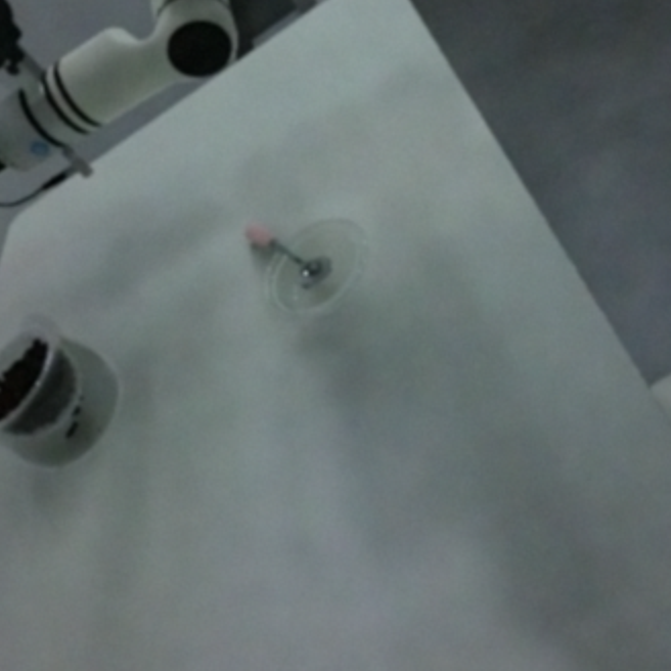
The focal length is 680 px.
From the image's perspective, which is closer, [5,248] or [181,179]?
[181,179]

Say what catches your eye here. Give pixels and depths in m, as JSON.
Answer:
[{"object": "glass", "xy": [74, 393], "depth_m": 0.519}, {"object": "spoon", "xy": [309, 271], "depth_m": 0.488}]

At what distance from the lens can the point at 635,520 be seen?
0.329m

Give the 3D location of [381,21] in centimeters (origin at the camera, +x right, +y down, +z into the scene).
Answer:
(4.7, -32.1, 66.6)

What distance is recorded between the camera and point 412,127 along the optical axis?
554 millimetres

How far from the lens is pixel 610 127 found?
140.8 cm

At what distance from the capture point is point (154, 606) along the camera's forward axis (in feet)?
1.467

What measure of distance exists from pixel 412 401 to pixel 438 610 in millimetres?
117

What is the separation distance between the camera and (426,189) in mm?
509

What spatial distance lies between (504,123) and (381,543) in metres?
1.389

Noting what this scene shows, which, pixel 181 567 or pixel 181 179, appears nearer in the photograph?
pixel 181 567

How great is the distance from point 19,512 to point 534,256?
45.6 cm

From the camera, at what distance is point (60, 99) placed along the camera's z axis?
47.9cm

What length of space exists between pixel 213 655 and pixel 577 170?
125.7 centimetres

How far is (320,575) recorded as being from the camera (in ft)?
1.304

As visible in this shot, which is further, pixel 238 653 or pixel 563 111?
pixel 563 111

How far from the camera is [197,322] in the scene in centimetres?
57.3

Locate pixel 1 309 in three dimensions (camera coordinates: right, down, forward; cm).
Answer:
(-39.5, -3.1, 78.1)
